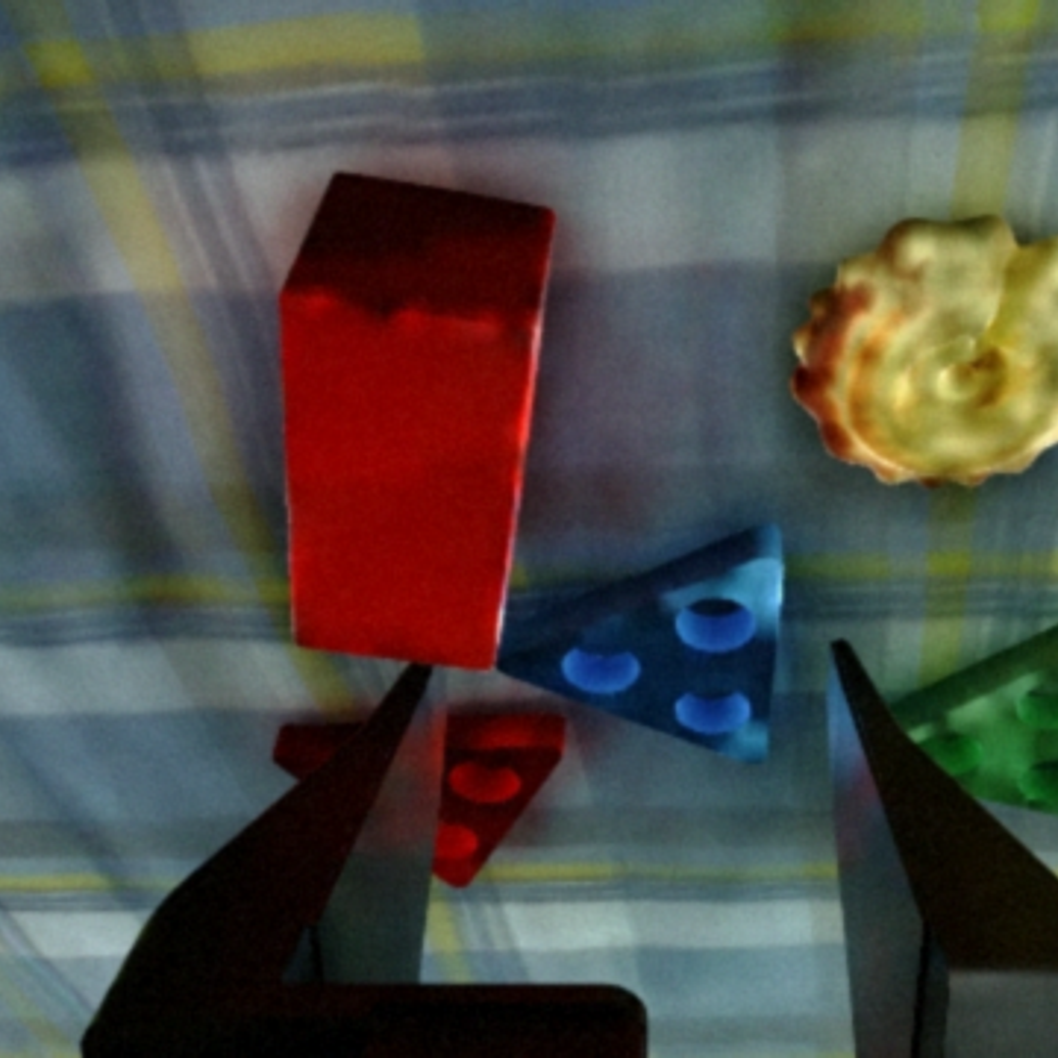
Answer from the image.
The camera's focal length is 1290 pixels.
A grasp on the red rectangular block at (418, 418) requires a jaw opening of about 1.1 inches.
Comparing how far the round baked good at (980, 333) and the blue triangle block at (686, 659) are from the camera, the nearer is the round baked good.
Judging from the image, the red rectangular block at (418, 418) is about 2.5 inches long.
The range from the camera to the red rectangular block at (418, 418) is 6.0 inches.
